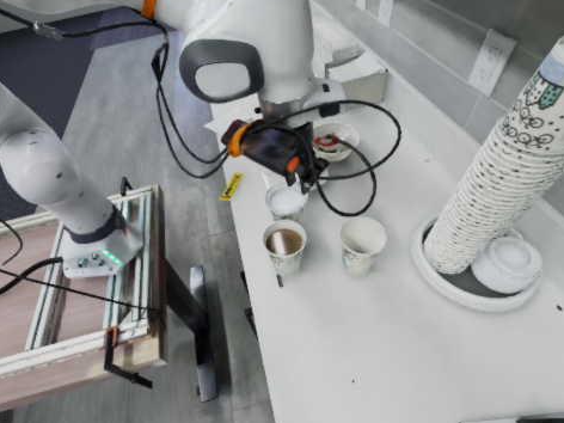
how wide the paper cup located at (279,233) is in centimeters? Answer: Approximately 8.6 cm.
Planning a pinch grasp: is the empty paper cup located at (357,256) narrower than the 10 cm finger gap? Reply YES or NO. Answer: YES.
Could you estimate how far the empty paper cup located at (357,256) is from the camera in centimeters? Answer: Approximately 55.7 cm.
Tell me the distance from the camera to the white round tray located at (472,295). [centimeters] Answer: Approximately 54.9 cm.
